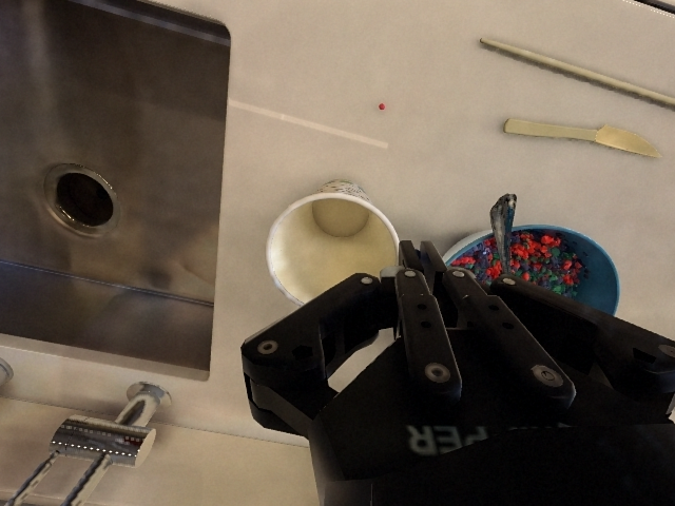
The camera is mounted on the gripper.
Operator: I need to know if the knife at (625, 141) is closer than 160 mm to the camera. True or false?
Robot: false
Operator: What's the camera depth reading for the thin beige rod at (550, 62)? In mm, please.
Robot: 234 mm from the camera.
Operator: Who's farther from the camera here, the spoon at (500, 232) or the blue bowl at (587, 292)?
Robot: The blue bowl, by depth.
Operator: If you measured from the camera, would the surface at (80, 481) or the surface at (234, 78) be closer?
Robot: The surface at (234, 78) sits closer.
